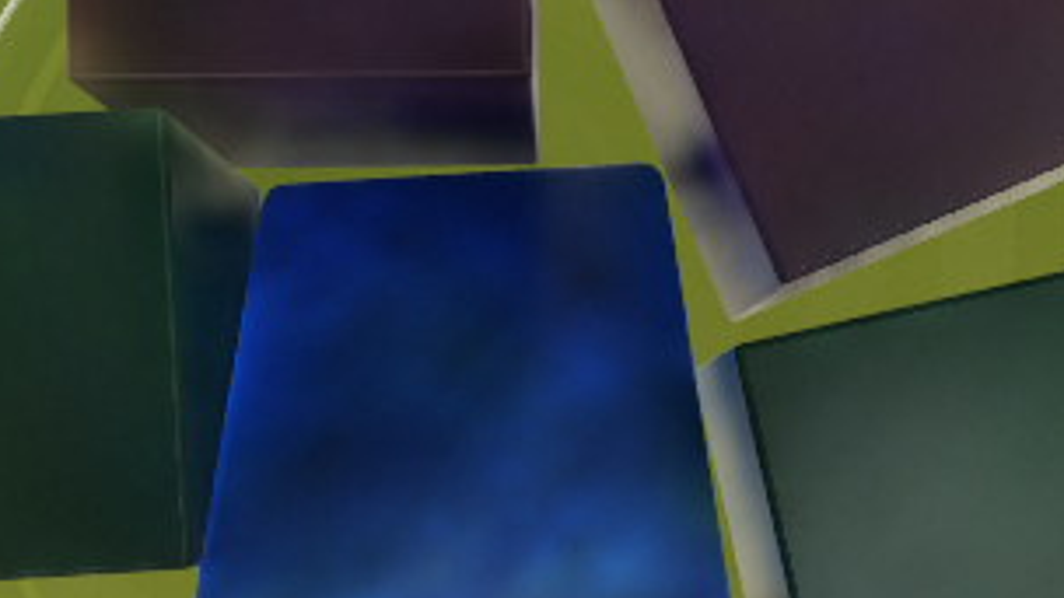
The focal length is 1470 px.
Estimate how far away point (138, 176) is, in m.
0.079
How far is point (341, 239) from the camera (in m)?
0.097
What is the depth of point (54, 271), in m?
0.079
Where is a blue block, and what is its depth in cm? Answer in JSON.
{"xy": [526, 396], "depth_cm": 8.6}
